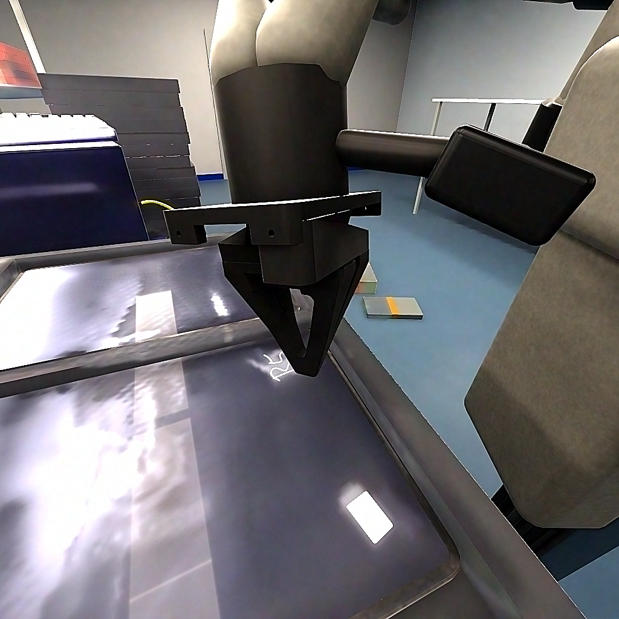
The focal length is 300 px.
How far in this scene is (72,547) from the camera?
0.127 metres

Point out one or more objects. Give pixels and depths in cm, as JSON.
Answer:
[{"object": "flat grey box", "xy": [369, 312], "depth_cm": 213.6}, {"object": "white keyboard", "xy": [57, 129], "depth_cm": 48.8}]

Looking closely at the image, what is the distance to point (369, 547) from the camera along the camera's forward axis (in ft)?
0.423

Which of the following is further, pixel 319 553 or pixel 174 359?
pixel 174 359

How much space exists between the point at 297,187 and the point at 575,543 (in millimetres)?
614

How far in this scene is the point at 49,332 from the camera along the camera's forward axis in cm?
24.0

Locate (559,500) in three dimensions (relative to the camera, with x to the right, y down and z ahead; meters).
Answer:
(0.232, 0.177, 0.277)

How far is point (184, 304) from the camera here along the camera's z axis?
276mm

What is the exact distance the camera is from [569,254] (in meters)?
0.261

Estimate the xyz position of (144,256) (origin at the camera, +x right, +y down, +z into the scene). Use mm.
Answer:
(-197, -64, 358)

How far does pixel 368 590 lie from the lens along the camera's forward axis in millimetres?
118

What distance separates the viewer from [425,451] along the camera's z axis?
0.153 meters

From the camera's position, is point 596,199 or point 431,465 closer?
point 431,465

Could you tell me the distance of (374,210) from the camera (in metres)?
0.174

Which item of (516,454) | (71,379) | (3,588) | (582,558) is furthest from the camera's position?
(582,558)

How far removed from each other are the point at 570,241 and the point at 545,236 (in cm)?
23.6

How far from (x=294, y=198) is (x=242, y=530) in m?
0.146

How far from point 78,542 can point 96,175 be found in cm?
53.9
